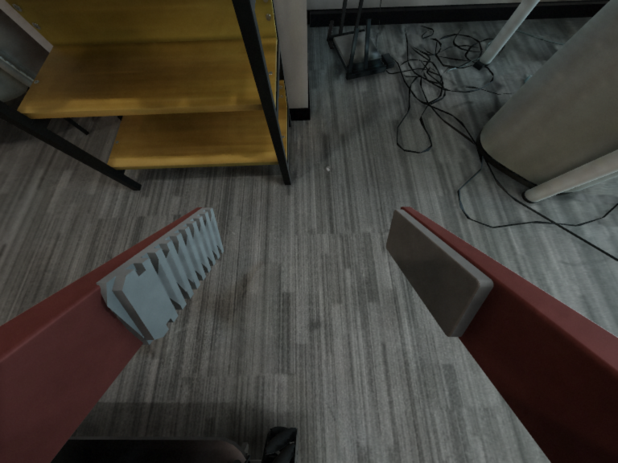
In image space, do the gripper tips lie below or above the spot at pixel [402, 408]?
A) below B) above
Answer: B) above
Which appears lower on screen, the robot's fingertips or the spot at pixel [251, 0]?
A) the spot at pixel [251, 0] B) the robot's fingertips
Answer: B) the robot's fingertips
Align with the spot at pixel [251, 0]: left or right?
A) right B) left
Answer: B) left
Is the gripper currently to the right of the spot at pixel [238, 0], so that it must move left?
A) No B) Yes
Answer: B) Yes
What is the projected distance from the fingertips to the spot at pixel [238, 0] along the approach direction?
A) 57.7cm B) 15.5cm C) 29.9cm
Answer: C) 29.9cm
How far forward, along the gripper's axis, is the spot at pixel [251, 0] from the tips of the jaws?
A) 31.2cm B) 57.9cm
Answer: A) 31.2cm
